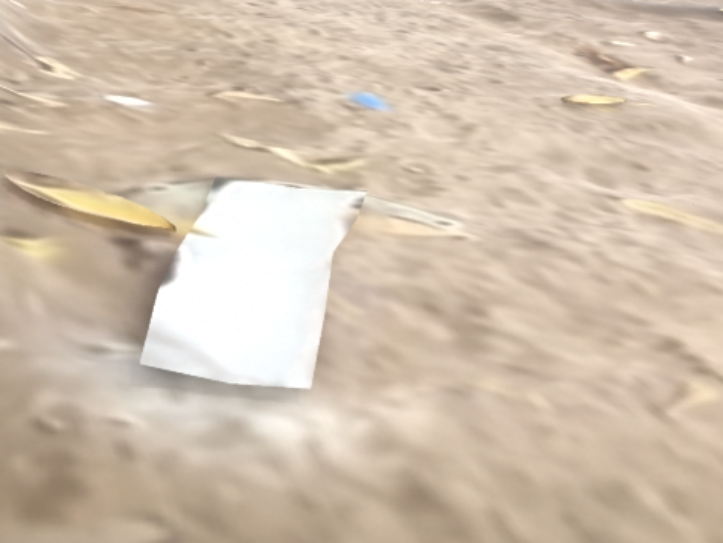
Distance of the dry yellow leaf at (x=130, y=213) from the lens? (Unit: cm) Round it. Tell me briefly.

I'd say 47 cm.

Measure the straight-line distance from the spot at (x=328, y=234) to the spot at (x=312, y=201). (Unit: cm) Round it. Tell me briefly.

Around 4 cm.

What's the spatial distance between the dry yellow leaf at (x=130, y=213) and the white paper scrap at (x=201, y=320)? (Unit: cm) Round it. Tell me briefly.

About 9 cm.

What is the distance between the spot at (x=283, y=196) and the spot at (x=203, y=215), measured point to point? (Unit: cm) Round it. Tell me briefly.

Around 4 cm.

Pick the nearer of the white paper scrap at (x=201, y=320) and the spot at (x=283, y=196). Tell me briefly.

The nearer one is the white paper scrap at (x=201, y=320).

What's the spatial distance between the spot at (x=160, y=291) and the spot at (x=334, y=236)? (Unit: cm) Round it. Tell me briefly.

8 cm or so.

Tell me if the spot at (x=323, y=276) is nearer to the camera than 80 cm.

Yes

